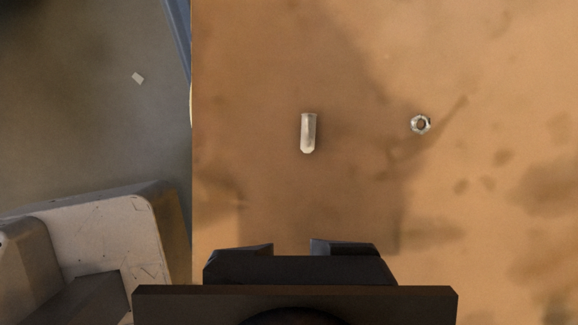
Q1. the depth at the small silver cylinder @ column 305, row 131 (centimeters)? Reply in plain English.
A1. From the viewpoint of this photo, the small silver cylinder @ column 305, row 131 is 21cm away.

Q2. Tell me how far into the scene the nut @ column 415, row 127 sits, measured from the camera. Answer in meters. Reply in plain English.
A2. The estimated depth of the nut @ column 415, row 127 from the camera is 0.22m.

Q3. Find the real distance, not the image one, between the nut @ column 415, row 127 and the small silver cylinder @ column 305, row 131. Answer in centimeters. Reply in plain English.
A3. The actual distance between the nut @ column 415, row 127 and the small silver cylinder @ column 305, row 131 is close to 7cm.

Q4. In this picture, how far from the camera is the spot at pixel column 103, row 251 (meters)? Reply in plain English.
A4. The range from the camera to the spot at pixel column 103, row 251 is 0.87m.

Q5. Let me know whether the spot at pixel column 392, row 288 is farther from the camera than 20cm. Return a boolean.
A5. false

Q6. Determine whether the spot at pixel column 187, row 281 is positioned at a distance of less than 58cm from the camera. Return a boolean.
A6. false

